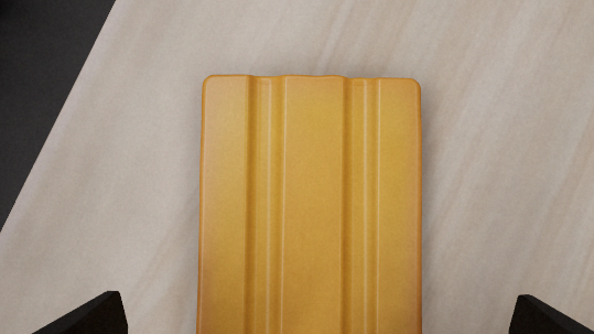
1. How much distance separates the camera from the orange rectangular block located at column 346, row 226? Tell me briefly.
Depth: 13.5 centimetres.
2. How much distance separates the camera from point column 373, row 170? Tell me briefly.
Depth: 13.5 centimetres.
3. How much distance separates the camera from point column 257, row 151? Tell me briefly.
Depth: 13.7 centimetres.
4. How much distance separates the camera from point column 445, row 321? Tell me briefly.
Depth: 16.0 centimetres.
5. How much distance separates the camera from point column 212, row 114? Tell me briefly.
Depth: 13.5 centimetres.
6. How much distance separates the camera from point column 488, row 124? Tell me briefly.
Depth: 16.1 centimetres.
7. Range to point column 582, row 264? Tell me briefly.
Roughly 15.9 centimetres.
